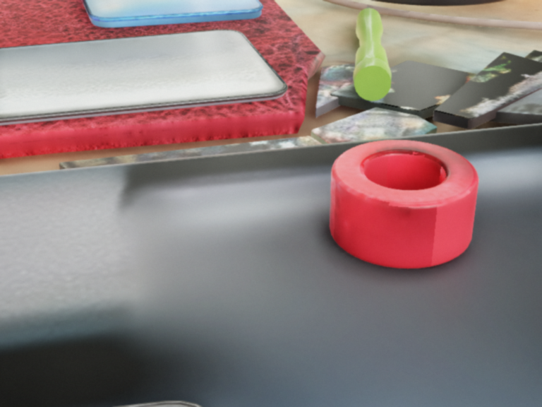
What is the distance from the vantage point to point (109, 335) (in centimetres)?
16.3

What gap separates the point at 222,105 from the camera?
315 mm

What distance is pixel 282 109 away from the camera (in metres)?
0.312

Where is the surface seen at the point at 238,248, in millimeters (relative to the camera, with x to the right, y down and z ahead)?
(-7, 10, 190)

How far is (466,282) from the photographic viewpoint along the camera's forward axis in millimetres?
178

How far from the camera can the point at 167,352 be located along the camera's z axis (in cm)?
15.9

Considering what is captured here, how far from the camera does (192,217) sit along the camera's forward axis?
0.659 feet

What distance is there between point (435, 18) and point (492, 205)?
0.769 feet

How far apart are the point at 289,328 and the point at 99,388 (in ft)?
0.120

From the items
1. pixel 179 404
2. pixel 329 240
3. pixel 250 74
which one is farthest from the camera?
pixel 250 74

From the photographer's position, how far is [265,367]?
15.5 centimetres

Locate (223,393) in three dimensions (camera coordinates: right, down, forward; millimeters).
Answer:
(-8, 32, 149)

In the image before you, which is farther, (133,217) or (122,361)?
(133,217)

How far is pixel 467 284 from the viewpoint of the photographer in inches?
6.99

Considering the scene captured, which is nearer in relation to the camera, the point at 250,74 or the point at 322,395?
the point at 322,395

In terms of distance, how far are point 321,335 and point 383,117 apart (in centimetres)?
16.5
